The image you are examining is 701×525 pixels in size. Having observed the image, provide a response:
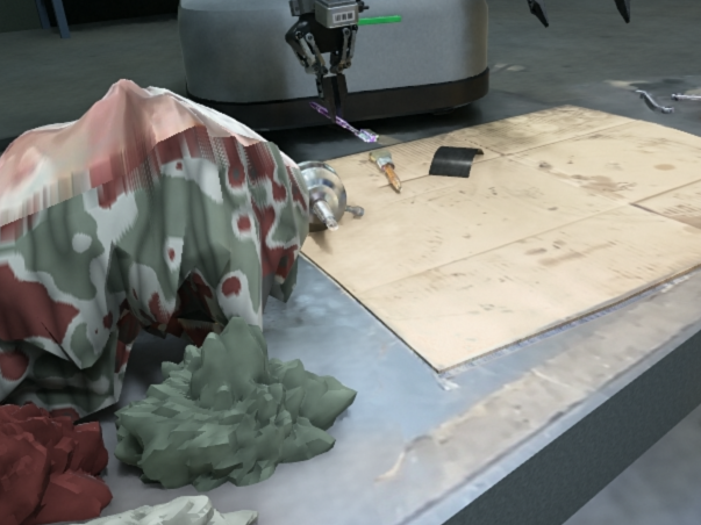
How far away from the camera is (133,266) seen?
50.7 centimetres

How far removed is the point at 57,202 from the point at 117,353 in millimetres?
149

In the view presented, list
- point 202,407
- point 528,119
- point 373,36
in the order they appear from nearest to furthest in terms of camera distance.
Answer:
point 202,407 → point 373,36 → point 528,119

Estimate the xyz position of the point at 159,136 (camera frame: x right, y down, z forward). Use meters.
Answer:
(-0.139, -0.093, 0.502)

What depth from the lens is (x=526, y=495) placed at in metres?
0.521

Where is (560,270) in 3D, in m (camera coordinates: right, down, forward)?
(0.234, 0.008, 0.744)

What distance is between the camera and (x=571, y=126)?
4.002 ft

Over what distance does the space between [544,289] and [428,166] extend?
0.416 m

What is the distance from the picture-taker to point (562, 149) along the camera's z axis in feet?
3.640

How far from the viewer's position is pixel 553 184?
97.4 centimetres

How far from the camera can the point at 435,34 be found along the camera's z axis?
3.819 feet

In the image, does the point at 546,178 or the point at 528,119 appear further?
the point at 528,119

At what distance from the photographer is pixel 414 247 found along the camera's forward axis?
2.687 ft

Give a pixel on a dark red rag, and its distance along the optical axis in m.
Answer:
(13,444), 0.466 m

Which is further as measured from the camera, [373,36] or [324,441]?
[373,36]

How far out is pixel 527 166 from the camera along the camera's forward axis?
1.046 meters

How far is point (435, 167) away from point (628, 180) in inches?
11.20

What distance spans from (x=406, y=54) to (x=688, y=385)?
74.1cm
